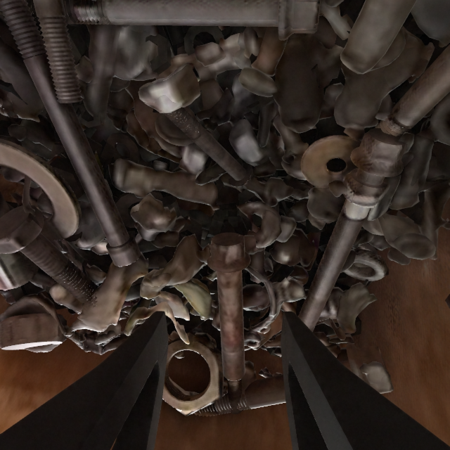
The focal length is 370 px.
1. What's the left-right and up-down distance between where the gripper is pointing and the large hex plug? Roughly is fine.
In its own frame, the gripper should go toward the large hex plug by 3in to the left and 1in down.
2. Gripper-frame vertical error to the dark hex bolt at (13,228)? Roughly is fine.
The gripper's vertical error to the dark hex bolt at (13,228), expressed in its own frame, is 1in up.
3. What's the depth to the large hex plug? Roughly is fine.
Relative to the camera, the large hex plug sits at a depth of 6in.
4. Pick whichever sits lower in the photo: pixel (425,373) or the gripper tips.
In the photo, pixel (425,373) appears lower than the gripper tips.
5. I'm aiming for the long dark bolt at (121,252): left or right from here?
In this image, the long dark bolt at (121,252) sits on the gripper's left.
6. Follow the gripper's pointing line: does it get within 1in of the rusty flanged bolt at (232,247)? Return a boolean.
true
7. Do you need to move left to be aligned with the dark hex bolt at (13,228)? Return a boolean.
true
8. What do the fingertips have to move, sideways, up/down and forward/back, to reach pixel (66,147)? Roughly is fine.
Measured from the fingertips in the gripper frame, pixel (66,147) lies 2in to the left, 2in up and 1in forward.
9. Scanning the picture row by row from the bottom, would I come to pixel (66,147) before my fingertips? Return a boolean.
False.
